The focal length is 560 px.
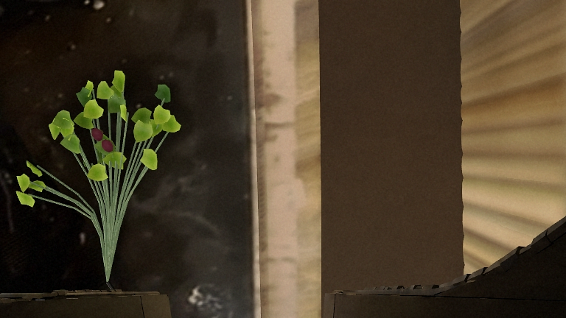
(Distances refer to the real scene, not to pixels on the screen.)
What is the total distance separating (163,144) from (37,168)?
0.058 meters

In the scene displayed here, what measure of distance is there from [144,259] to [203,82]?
0.085 metres

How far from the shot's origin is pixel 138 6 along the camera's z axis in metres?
0.251

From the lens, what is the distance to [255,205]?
25.2 centimetres

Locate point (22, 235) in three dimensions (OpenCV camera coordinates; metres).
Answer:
(-0.118, 0.035, 0.253)

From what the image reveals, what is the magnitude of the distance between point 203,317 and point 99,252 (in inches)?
2.19

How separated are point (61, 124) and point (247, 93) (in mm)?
82

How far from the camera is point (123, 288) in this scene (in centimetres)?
25.3

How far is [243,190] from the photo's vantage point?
25.2 cm

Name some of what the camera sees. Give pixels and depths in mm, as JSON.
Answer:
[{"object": "green sprig", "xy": [61, 118], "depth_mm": 239}]

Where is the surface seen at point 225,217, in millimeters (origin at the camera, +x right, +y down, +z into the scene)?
(-26, 26, 252)

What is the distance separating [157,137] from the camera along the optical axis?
0.826ft

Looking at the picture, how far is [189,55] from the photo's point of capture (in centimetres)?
25.1

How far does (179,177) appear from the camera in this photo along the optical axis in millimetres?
252

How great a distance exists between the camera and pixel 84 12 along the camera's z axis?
25.1cm
